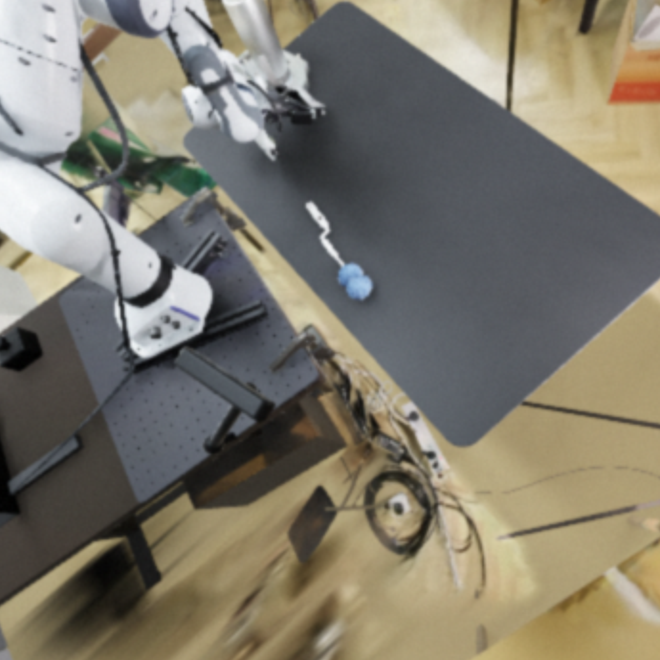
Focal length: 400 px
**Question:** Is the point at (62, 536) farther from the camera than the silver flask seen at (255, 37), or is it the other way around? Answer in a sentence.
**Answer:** In this photo, of the point at (62, 536) and the silver flask seen at (255, 37), the more distant one is the silver flask seen at (255, 37).

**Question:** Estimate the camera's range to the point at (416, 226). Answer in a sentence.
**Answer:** The point at (416, 226) is at a depth of 1030mm.

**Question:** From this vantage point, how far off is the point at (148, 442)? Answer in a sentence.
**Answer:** The point at (148, 442) has a depth from the camera of 949mm.

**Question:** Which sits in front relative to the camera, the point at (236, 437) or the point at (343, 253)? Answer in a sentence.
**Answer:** Measured from the camera, the closer of the point at (236, 437) and the point at (343, 253) is the point at (236, 437).

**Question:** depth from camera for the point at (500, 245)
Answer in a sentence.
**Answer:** The camera sees the point at (500, 245) at a depth of 934mm.

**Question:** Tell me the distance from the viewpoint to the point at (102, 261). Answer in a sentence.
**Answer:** The z-distance from the camera to the point at (102, 261) is 746mm.

